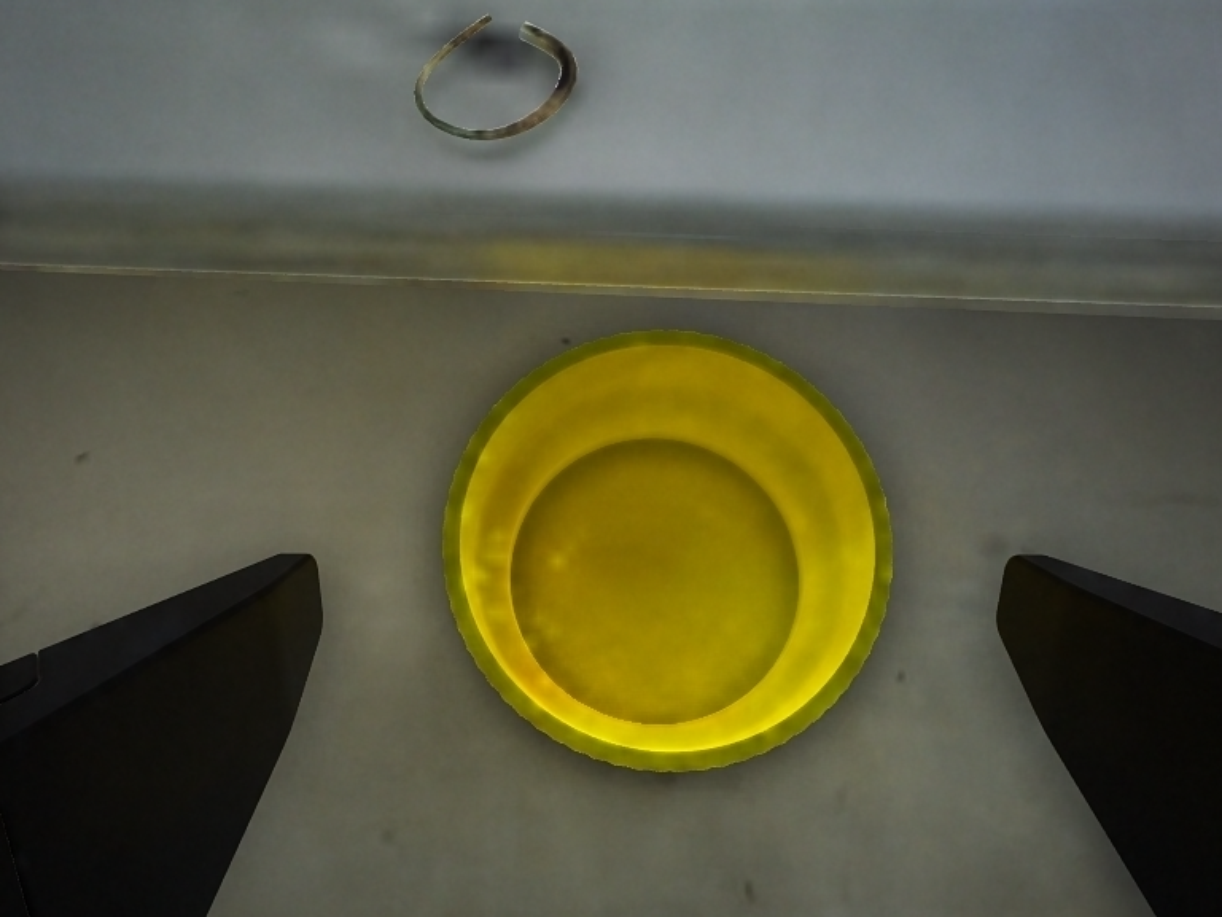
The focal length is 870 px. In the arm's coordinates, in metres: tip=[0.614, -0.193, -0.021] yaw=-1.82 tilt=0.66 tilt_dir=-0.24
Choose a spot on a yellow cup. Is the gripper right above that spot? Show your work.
Yellow cup: at (661, 583)
Going straight down, the gripper lands at: (649, 628)
Error right in the image ≈ 0.002 m
Error up in the image ≈ 0.008 m
Image right, in the arm's axes = (cos(yaw), sin(yaw)) = (cos(-1.82), sin(-1.82)) = (-0.247, -0.969)
Image up, in the arm's axes = (-sin(yaw), cos(yaw)) = (0.969, -0.247)
Move = error right × image right + error up × image up = 0.002 × (-0.247, -0.969) + 0.008 × (0.969, -0.247) = (0.007, -0.004) m
Target = tip + move = (0.614, -0.193) + (0.007, -0.004) = (0.621, -0.197) m
Distance to move = √(0.007² + (-0.004)²) = 0.008 m
Lined up (within 0.02 m)? 0.008 < 0.02, so yes
